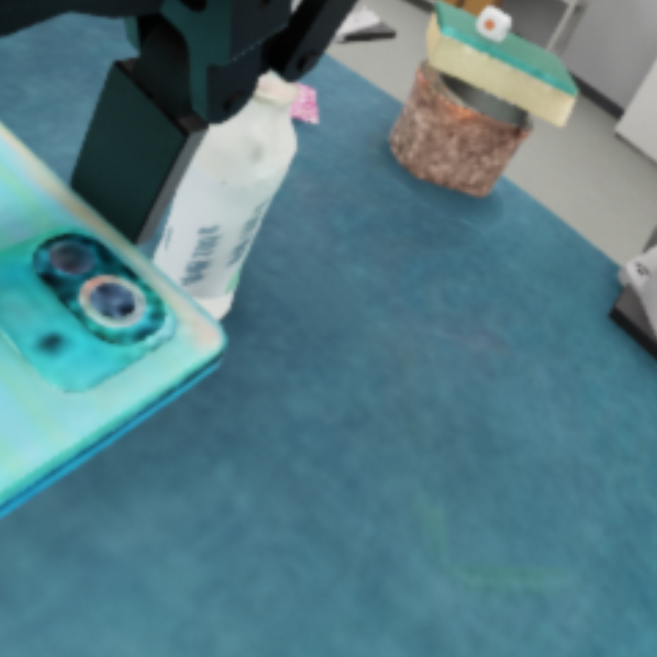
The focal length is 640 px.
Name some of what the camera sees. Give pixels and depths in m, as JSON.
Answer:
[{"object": "reddish-brown mottled container", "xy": [430, 138], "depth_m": 0.408}, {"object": "green sponge", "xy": [537, 75], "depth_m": 0.371}]

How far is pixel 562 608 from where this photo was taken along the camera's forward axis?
0.242 meters

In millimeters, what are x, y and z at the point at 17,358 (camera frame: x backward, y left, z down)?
(-97, 50, 6)

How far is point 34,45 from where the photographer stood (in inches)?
14.33

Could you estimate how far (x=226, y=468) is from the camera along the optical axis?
228mm

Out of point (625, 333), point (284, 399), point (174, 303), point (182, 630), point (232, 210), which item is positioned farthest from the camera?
point (625, 333)

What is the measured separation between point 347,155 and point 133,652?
0.332 metres

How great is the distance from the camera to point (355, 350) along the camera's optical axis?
29.6cm

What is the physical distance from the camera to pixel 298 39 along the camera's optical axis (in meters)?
0.108

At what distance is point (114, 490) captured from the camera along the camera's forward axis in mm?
204

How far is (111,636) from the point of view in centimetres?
17.2

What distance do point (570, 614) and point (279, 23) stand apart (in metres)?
0.253

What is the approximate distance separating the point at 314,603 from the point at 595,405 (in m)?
0.207

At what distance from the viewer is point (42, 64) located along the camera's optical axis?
1.156ft

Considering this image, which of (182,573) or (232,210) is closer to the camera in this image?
(182,573)

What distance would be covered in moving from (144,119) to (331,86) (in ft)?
1.329

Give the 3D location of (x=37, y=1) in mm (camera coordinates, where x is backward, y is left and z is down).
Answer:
(-55, 30, -33)

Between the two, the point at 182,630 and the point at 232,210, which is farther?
the point at 232,210
